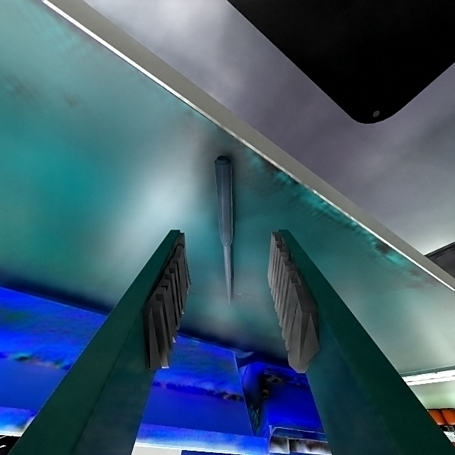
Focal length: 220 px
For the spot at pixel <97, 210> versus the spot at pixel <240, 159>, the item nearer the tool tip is the spot at pixel <240, 159>.
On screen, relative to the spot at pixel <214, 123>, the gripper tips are lower.
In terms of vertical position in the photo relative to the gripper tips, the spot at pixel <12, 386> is further down.
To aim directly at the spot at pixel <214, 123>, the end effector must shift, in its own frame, up.
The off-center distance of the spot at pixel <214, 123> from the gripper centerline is 0.6 cm to the left.
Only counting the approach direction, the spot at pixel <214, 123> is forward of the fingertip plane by 1.6 cm.
